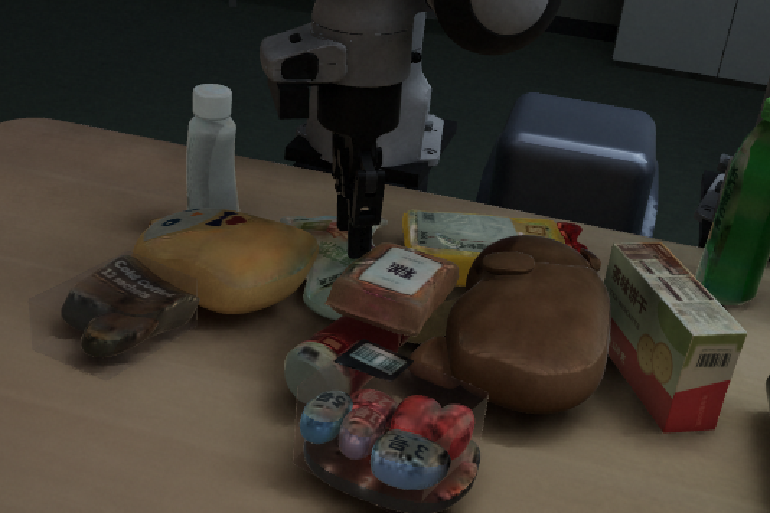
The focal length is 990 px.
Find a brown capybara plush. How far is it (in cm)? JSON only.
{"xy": [503, 343], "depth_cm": 76.8}
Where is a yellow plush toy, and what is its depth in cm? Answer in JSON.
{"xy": [266, 264], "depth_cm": 86.3}
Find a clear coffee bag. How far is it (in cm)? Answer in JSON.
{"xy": [80, 323], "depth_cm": 76.9}
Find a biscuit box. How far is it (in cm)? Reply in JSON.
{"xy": [652, 335], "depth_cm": 81.1}
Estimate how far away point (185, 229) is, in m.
0.896
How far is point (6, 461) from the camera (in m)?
0.692
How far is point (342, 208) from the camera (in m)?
0.965
